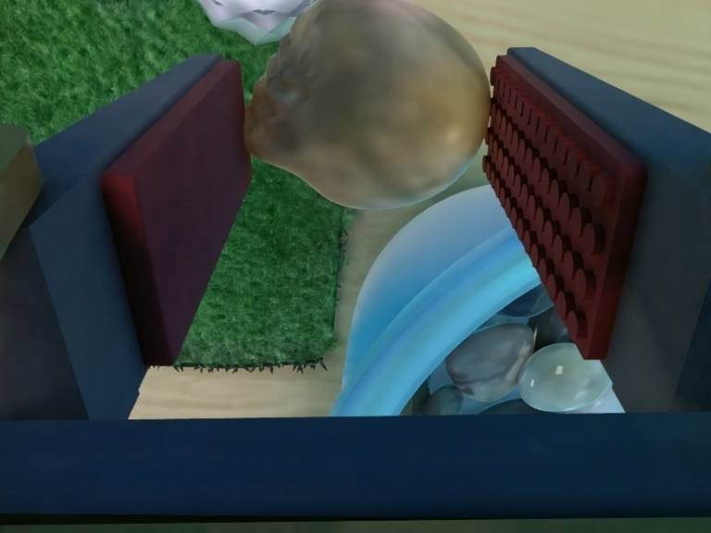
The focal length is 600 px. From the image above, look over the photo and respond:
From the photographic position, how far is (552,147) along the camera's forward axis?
6.9 centimetres

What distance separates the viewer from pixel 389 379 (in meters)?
0.142

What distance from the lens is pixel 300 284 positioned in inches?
12.43

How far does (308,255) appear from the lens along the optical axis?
0.311m

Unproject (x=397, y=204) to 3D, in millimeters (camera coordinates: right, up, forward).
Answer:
(8, 12, 112)

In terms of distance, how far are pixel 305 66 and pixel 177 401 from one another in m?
0.279

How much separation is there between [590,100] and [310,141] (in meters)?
0.044

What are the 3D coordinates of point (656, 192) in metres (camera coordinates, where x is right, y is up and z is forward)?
(0.026, 0.006, 0.051)

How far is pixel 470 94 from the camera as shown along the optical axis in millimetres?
95

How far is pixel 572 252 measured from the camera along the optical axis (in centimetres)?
6.3

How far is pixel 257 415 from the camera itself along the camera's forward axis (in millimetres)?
339

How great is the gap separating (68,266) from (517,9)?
292 mm

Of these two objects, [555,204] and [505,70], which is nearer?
[555,204]

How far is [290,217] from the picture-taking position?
1.010ft

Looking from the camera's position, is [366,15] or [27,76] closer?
[366,15]

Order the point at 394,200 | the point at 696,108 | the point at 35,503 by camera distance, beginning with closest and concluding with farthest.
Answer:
the point at 35,503
the point at 394,200
the point at 696,108
